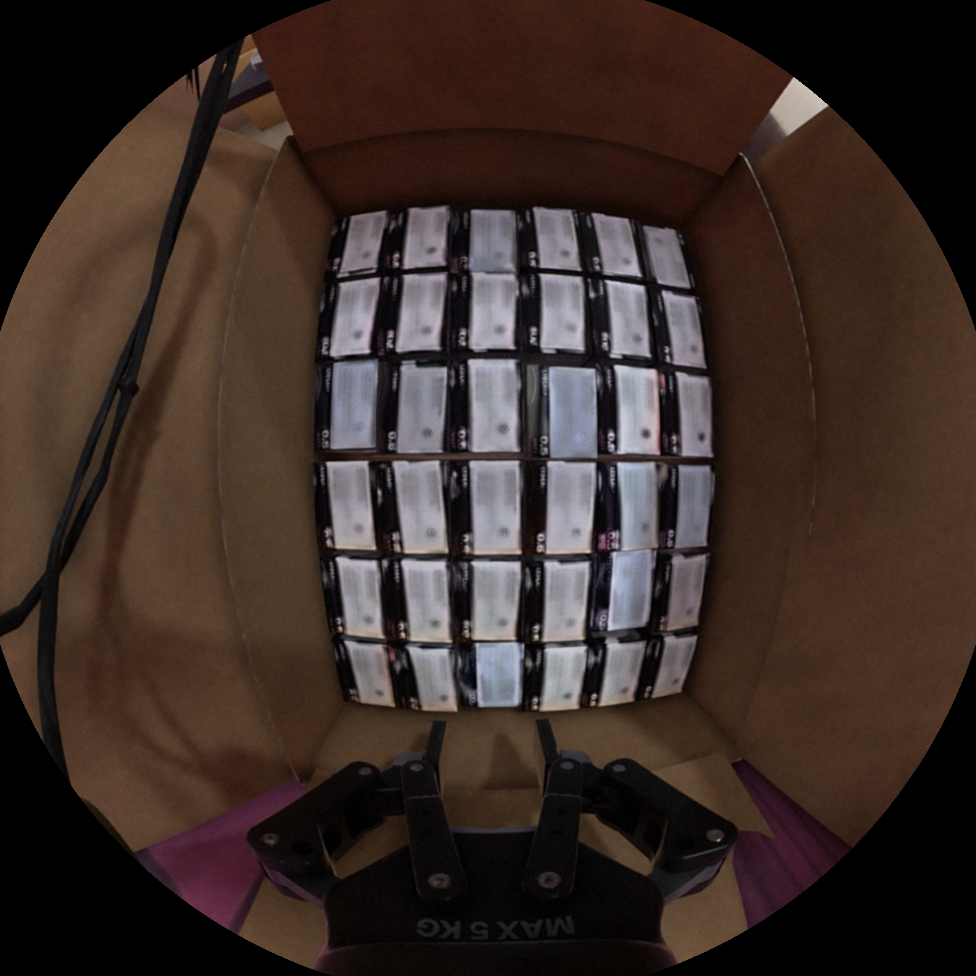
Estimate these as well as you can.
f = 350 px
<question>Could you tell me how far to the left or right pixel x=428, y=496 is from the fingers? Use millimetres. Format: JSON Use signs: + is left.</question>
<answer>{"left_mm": 32}</answer>
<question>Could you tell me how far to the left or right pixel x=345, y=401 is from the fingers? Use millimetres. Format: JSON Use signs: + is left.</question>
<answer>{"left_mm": 80}</answer>
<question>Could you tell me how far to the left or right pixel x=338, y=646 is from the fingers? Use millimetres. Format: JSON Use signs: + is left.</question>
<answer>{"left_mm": 94}</answer>
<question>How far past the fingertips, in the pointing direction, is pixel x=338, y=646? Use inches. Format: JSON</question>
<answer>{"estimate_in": 1.7}</answer>
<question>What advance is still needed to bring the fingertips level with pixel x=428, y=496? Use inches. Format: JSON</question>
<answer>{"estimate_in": 1.0}</answer>
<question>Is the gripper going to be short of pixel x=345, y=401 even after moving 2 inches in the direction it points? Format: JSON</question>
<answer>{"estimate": false}</answer>
